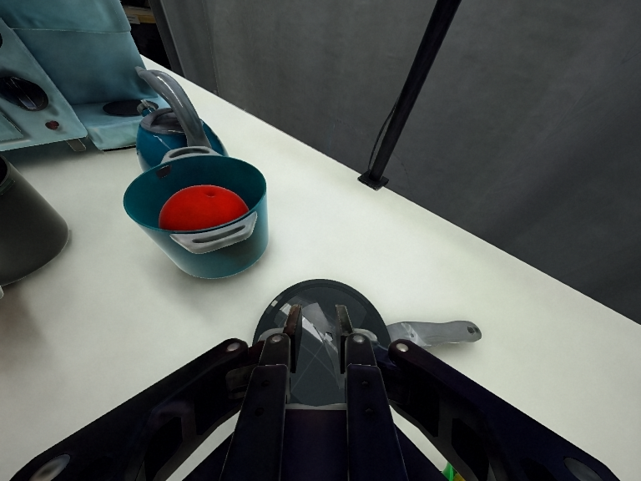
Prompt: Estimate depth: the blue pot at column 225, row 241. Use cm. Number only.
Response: 13.9

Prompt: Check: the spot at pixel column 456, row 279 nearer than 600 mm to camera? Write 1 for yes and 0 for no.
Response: 1

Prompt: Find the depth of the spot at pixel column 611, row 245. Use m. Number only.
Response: 0.555

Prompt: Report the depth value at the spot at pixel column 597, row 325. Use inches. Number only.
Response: 9.0

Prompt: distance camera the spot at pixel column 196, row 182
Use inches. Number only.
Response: 8.7

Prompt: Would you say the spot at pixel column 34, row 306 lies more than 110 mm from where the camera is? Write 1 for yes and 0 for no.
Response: 1

